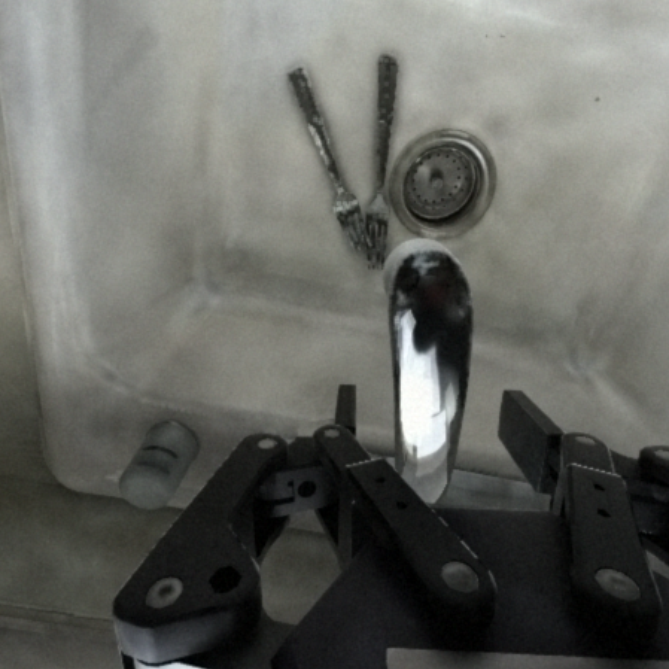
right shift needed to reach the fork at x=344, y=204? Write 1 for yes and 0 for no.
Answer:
0
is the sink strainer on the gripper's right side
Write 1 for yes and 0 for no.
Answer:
1
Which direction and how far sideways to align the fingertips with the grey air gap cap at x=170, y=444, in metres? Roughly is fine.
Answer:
left by 0.17 m
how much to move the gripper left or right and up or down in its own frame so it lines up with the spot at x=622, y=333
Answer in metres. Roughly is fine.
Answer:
right by 0.28 m, down by 0.04 m
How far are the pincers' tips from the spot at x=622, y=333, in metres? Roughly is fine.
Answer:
0.41 m
